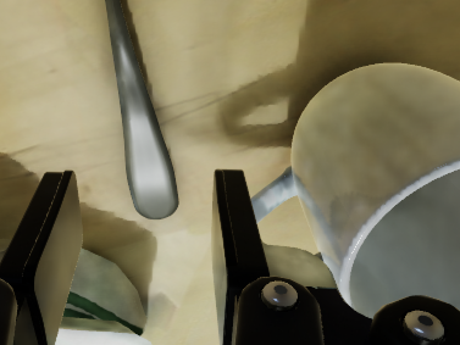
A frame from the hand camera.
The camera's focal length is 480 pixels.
Query: Going 0.026 metres along the direction the fingers point: short of the spot at pixel column 439, row 105 still? Reply YES or NO.
Result: YES
Query: If the jaws kept going straight ahead, would they pass within 0.034 metres of the silver spoon at column 154, row 188? Reply YES or NO.
Result: NO
Query: Measure how far the spot at pixel column 105, row 127 is from the gripper's fingertips. (in m) A rough figure will do. Use a full sentence.
Result: The distance from the fingertips to the spot at pixel column 105, row 127 is 0.12 metres.
Query: How much more forward travel do the fingers need to be level with the silver spoon at column 154, row 188? (in m) A rough figure will do. Use a full sentence.
Result: Along where the gripper points, the separation between its tips and the silver spoon at column 154, row 188 is 0.10 metres.
